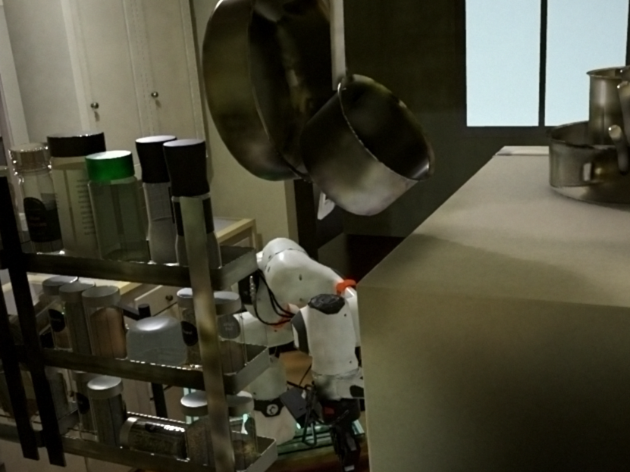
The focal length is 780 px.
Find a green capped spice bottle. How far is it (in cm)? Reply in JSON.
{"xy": [108, 192], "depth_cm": 85.9}
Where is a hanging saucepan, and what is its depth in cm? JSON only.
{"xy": [390, 142], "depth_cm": 103.3}
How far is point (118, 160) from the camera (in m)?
0.854
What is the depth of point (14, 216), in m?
0.918
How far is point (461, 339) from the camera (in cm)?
80.3
